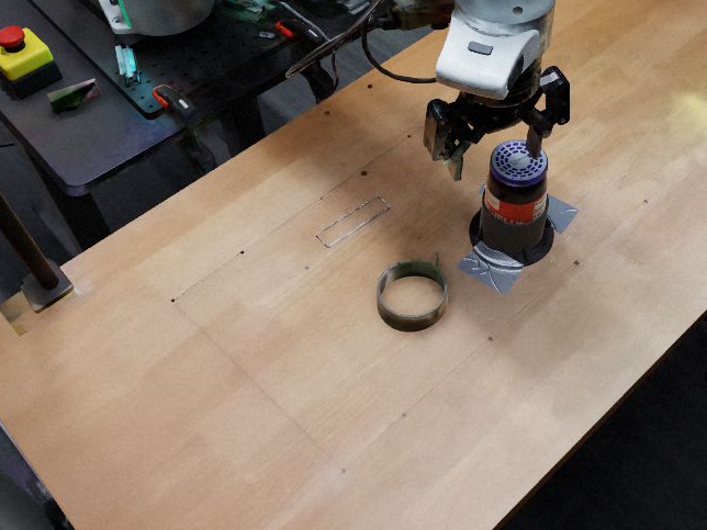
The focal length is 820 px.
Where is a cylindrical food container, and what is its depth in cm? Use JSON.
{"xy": [497, 196], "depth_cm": 93.8}
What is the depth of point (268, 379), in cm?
91.6
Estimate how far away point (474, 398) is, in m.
0.893
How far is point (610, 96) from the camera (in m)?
1.184
